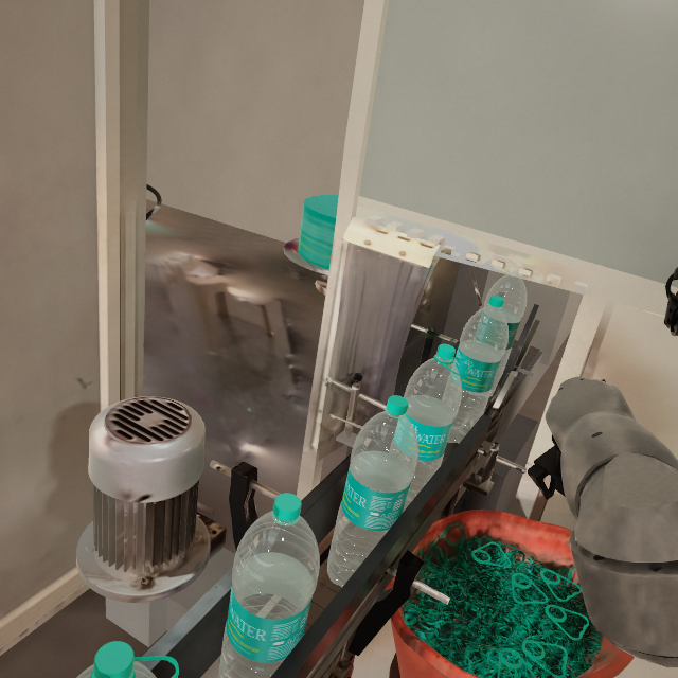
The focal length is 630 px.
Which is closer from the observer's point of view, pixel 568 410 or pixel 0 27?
pixel 568 410

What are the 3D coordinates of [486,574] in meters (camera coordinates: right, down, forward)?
(0.258, 0.411, 1.096)

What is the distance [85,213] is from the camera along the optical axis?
4.888ft

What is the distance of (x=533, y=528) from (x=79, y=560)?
0.76m

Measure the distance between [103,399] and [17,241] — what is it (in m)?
0.54

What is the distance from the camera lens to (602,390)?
2.431 ft

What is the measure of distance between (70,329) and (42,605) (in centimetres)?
82.3

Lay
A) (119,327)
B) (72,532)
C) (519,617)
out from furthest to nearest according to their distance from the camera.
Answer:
(72,532), (119,327), (519,617)

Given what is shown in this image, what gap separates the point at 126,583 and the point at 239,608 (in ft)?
0.88

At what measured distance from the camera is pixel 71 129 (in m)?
1.39

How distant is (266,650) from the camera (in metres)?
0.70

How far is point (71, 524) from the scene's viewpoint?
1797 millimetres

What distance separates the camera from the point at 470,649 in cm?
95.0

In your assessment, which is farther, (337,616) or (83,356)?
(83,356)

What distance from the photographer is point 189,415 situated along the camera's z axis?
2.832ft

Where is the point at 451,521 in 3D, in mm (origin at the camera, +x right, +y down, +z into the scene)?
(203, 329, 1132)

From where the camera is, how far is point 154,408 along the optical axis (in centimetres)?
86.6

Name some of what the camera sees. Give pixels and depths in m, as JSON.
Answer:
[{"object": "dark conveyor guide rails", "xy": [382, 555], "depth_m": 0.851}, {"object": "water bottle", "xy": [361, 529], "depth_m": 0.919}, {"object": "red container", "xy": [548, 542], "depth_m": 1.111}, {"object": "grey motor", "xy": [148, 560], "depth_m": 0.879}]
